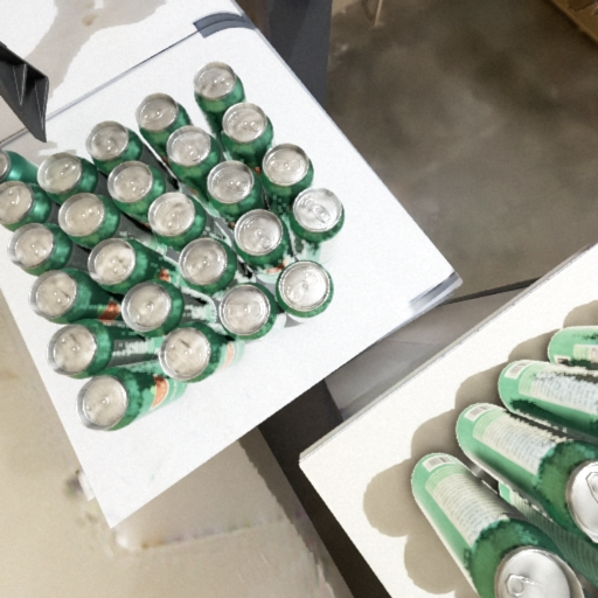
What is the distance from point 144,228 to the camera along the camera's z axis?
32.7 centimetres

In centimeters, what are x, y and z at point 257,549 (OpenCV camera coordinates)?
(-12.1, 73.0, 67.5)

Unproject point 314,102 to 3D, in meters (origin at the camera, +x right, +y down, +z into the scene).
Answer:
(0.031, -0.384, 0.452)

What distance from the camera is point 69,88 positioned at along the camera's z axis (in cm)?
44.5

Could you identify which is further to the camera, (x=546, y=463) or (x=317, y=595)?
(x=317, y=595)

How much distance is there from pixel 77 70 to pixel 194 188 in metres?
0.44

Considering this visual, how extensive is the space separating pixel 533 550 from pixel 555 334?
0.764 feet

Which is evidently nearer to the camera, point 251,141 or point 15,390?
point 251,141

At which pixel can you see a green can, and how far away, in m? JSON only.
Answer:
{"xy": [510, 458], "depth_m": 0.196}

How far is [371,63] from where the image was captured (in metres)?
1.50

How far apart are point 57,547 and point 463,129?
219.5 cm

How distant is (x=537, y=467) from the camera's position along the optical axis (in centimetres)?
17.4

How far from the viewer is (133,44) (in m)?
0.46

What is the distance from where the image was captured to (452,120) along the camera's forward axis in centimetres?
141.2

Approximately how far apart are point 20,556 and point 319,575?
3.470 feet

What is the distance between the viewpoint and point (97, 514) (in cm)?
38.5

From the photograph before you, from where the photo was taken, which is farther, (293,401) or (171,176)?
(293,401)

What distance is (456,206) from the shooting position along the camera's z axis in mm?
1330
